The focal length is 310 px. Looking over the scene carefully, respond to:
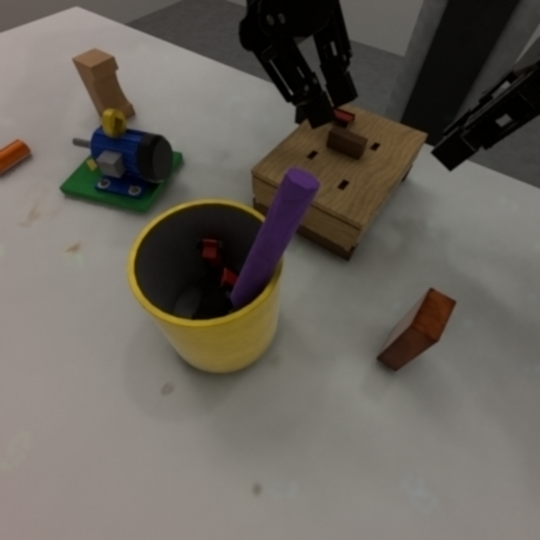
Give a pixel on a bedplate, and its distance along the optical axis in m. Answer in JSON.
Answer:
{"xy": [84, 180], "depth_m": 0.282}

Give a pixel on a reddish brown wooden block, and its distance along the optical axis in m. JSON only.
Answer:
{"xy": [418, 327], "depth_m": 0.157}

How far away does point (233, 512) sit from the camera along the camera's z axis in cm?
16.3

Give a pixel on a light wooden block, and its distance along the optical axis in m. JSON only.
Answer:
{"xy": [101, 78], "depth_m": 0.309}

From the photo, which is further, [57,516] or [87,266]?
[87,266]

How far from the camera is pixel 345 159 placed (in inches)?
9.65

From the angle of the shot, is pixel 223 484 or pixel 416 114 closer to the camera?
pixel 223 484

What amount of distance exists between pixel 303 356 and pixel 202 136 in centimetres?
25.7

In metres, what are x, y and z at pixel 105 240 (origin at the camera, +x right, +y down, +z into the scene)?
(-0.137, -0.024, 0.256)

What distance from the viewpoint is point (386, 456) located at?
177 mm

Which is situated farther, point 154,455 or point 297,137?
point 297,137

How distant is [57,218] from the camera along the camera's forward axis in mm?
268

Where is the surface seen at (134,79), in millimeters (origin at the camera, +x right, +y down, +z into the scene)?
(-173, -244, 394)

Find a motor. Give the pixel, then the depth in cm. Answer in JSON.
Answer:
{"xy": [128, 157], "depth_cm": 25.4}

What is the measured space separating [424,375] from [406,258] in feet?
0.306

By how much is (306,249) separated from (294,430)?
135 millimetres

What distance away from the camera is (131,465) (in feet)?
0.568

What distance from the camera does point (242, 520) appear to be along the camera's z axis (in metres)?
0.161

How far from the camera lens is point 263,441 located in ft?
0.592

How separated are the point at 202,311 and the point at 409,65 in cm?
60.8

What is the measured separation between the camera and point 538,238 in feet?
0.872
